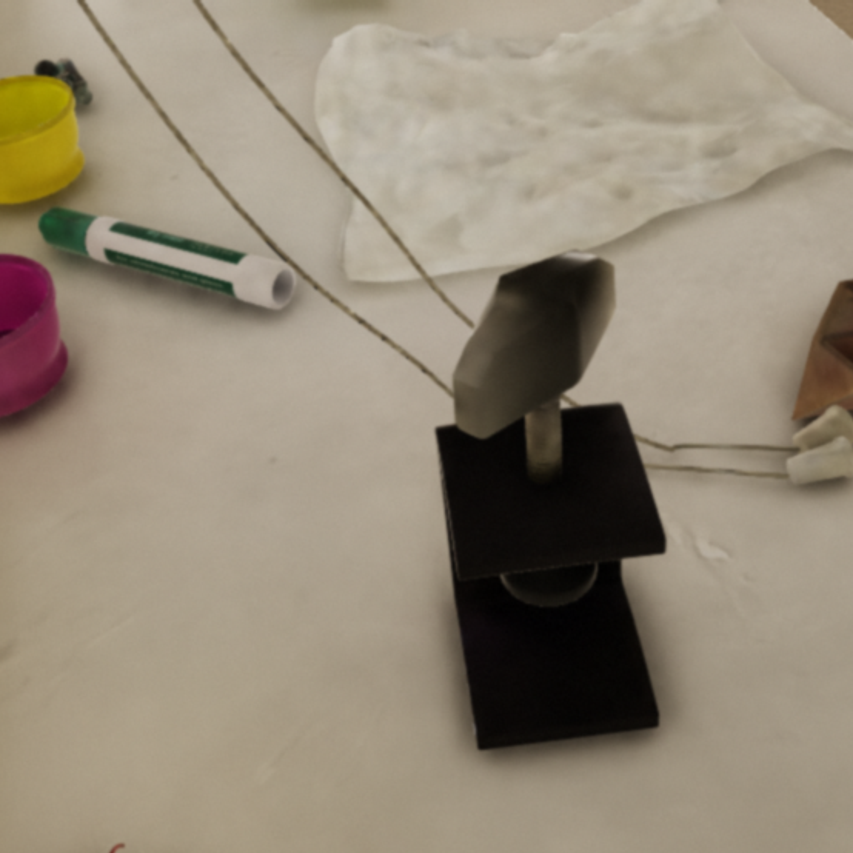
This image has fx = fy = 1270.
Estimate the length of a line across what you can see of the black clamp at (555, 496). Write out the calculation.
Physical span ≈ 4.8 cm
Opposite edges: (443, 511), (649, 484)
Span in pixels = √((649 − 443)² + (511 − 484)²) = 208 px
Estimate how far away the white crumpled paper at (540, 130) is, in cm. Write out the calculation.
Physical span ≈ 20.2 cm
Opposite edges: (334, 159), (800, 95)
Span in pixels = √((800 − 334)² + (159 − 95)²) = 470 px
Depth = focal length × physical span ÷ span in pixels = 1270 × 20.2 ÷ 470 = 54.6 cm
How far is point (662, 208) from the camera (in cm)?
48.7
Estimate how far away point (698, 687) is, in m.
0.336
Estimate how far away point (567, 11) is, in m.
0.643
